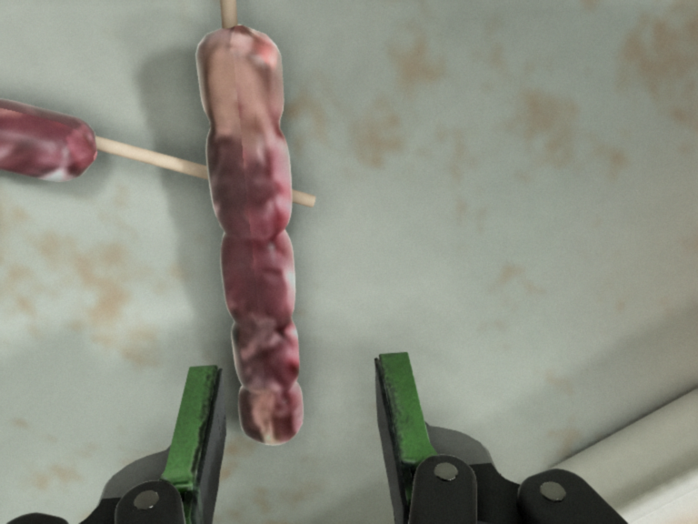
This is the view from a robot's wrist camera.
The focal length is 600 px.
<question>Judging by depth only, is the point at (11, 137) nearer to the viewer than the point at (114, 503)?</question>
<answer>no</answer>
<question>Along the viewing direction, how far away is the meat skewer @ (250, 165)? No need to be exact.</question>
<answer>0.17m</answer>
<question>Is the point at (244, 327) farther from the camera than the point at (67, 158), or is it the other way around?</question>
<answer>the point at (244, 327)</answer>
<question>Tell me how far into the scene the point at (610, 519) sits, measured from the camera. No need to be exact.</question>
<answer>0.10m</answer>
